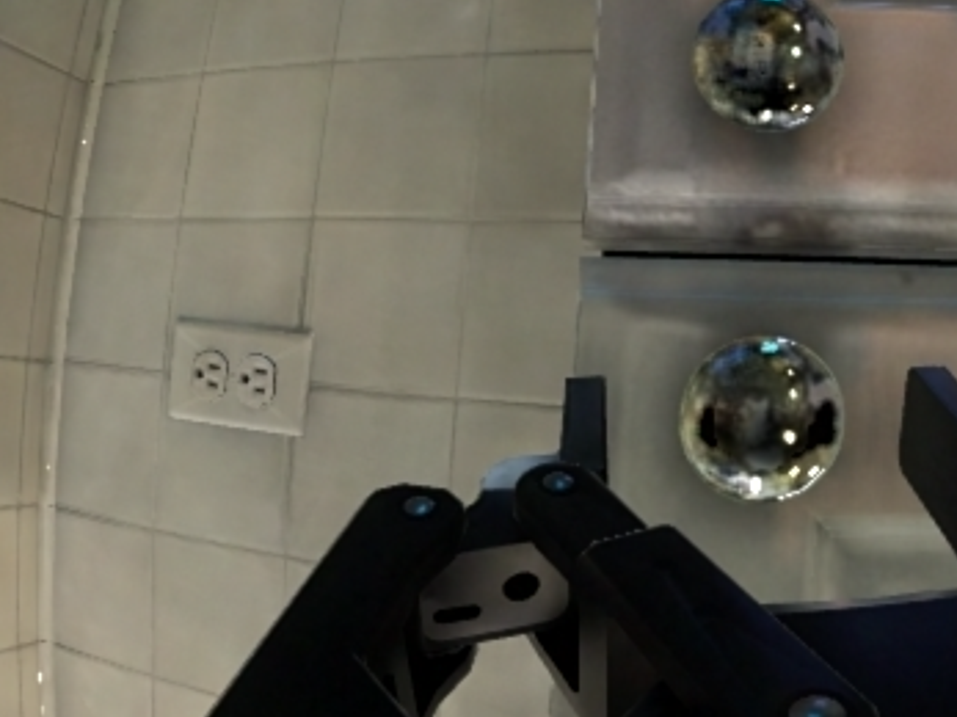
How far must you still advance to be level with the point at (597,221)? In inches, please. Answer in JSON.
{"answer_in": 2.1}
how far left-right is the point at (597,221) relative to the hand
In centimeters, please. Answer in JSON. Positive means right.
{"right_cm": -2.9}
